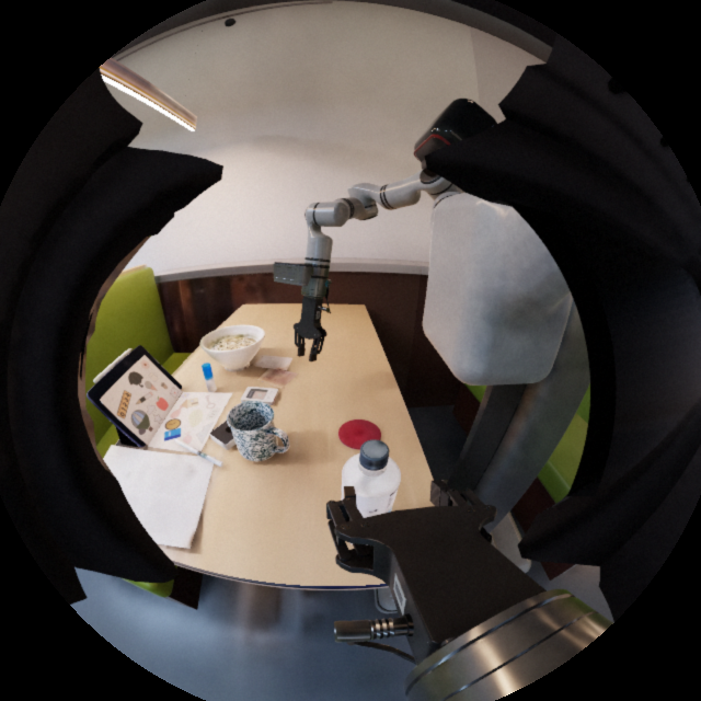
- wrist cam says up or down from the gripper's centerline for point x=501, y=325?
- Up
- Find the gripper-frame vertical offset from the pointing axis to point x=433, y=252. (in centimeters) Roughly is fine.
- 30 cm up
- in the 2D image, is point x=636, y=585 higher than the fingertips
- No
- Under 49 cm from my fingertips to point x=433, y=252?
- Yes
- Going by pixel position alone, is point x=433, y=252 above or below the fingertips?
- Above
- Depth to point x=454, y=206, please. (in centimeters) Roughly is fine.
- Approximately 30 cm
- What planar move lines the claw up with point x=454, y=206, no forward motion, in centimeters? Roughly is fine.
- 11 cm right, 32 cm up
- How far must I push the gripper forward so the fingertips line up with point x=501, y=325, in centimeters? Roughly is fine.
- Approximately 6 cm
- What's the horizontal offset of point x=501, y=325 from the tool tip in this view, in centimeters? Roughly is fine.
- 15 cm right
